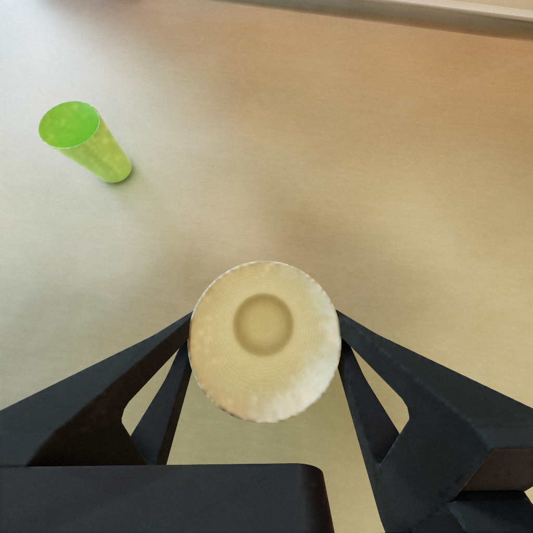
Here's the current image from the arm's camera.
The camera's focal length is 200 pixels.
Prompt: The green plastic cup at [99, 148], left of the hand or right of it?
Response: I'd say left.

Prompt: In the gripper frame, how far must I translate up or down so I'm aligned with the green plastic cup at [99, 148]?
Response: Looks like 10.3 centimeters up.

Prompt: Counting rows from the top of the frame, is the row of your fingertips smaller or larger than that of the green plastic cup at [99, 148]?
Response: The row number is larger for the fingertips.

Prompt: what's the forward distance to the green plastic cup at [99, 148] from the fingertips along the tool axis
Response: I'd say 22.3 centimeters.

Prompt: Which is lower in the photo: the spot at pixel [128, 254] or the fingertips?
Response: In the photo, the fingertips appear lower than the spot at pixel [128, 254].

